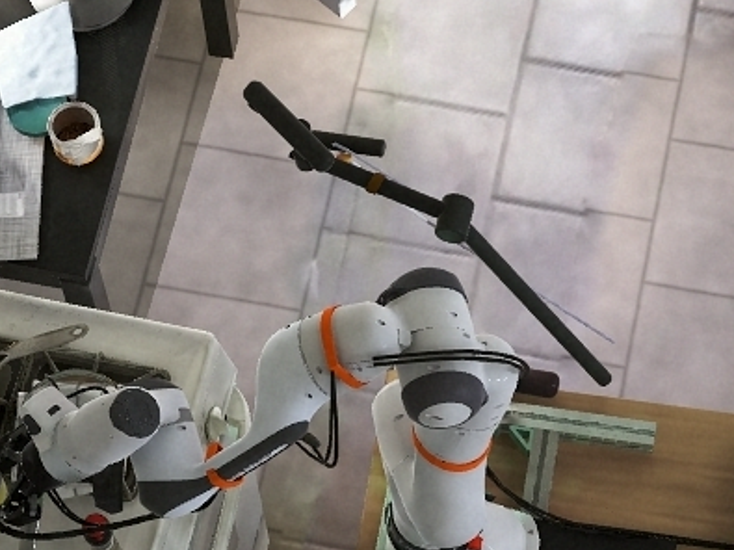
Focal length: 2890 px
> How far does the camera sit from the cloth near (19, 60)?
476cm
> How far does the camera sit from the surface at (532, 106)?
555cm
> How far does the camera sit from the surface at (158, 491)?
379cm
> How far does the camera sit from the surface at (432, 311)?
374cm
